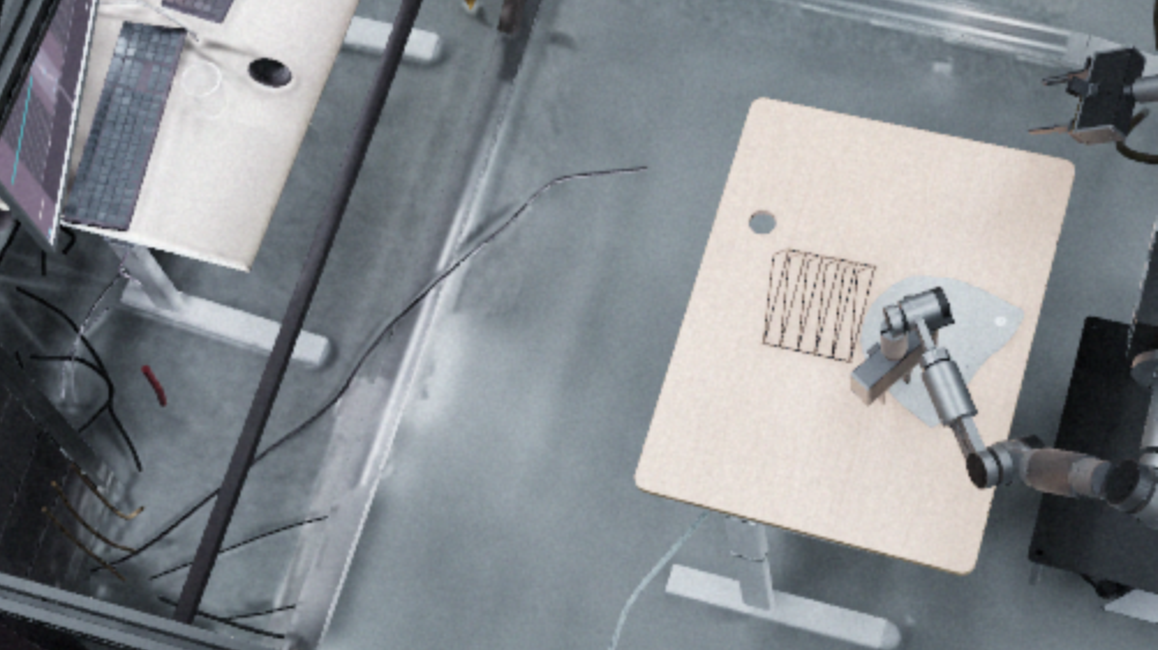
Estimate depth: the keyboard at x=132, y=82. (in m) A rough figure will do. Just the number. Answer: 4.2
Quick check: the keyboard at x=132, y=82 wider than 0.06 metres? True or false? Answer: True
